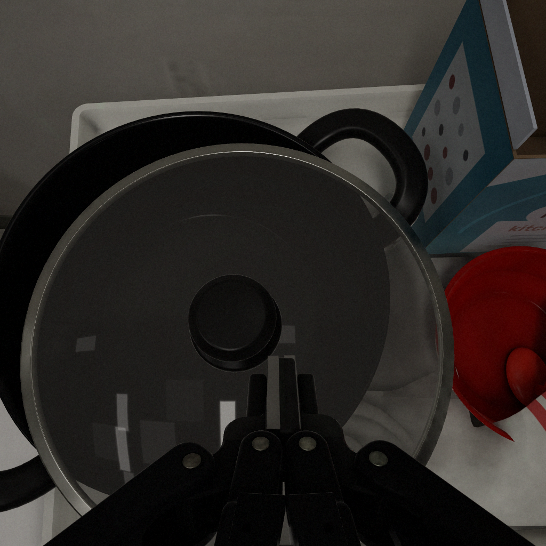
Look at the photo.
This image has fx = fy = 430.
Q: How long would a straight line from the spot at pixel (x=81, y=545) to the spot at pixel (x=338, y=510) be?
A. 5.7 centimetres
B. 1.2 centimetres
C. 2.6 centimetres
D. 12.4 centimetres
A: A
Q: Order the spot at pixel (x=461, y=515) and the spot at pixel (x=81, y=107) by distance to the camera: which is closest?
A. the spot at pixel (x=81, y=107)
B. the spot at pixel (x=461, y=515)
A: B
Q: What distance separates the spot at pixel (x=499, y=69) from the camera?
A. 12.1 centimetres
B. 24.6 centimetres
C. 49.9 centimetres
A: B
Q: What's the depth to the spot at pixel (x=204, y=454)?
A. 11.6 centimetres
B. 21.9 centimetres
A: A
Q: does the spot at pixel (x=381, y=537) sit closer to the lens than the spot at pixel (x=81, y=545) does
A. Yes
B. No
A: B
